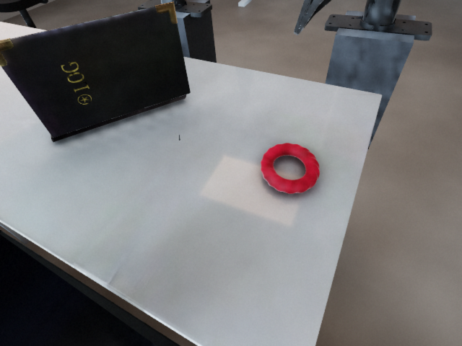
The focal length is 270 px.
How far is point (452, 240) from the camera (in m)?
1.052
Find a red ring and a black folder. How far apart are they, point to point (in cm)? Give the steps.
Red ring: at (289, 184), depth: about 32.3 cm
Black folder: at (131, 58), depth: about 38.5 cm
Offset across the image: about 27.3 cm
Depth offset = 38.5 - 32.3 = 6.2 cm
Total distance = sqrt(offset across the image^2 + depth offset^2) = sqrt(27.3^2 + 6.2^2) = 28.0 cm
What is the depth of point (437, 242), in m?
1.050
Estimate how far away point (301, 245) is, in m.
0.290
